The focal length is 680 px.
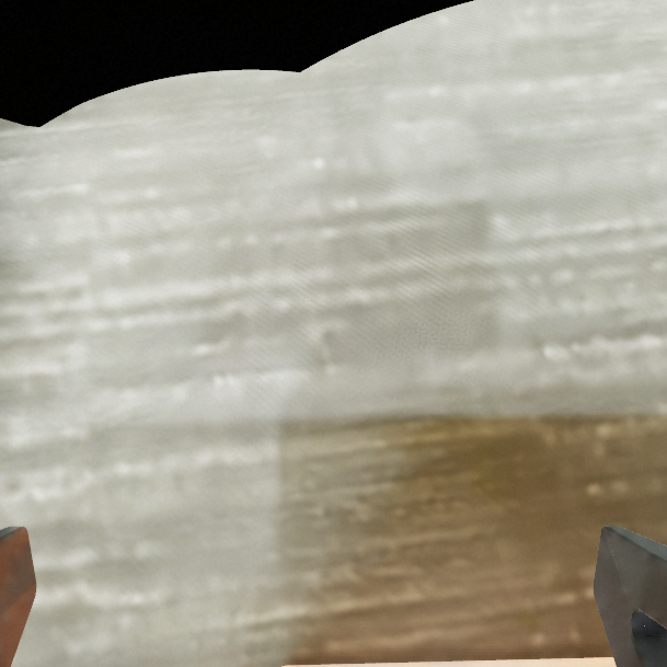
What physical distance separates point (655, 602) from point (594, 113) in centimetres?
39.3

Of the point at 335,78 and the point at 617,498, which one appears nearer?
the point at 617,498

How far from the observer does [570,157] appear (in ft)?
1.368

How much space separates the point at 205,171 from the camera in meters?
0.413

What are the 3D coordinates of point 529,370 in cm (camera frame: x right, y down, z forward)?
(10.4, 2.0, 36.3)

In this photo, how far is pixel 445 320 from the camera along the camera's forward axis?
1.228 ft

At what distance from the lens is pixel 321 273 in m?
0.386

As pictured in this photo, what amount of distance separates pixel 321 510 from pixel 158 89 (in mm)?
286

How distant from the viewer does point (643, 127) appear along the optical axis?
42.6cm

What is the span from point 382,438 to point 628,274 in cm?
16.9

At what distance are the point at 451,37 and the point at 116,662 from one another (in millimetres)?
415

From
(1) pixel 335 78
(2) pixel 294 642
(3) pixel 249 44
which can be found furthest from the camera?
(1) pixel 335 78

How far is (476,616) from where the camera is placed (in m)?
0.316

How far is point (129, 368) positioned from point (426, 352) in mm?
159

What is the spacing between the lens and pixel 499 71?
0.444m

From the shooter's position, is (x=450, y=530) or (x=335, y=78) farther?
(x=335, y=78)

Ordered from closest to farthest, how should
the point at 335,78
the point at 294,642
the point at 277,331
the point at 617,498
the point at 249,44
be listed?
1. the point at 249,44
2. the point at 294,642
3. the point at 617,498
4. the point at 277,331
5. the point at 335,78

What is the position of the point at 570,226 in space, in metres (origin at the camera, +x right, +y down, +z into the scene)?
(0.138, -0.062, 0.398)

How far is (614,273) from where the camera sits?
1.265ft

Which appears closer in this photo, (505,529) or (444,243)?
(505,529)

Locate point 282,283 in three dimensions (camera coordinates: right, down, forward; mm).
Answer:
(-29, -28, 384)

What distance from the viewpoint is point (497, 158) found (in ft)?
1.367

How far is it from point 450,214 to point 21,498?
0.908ft
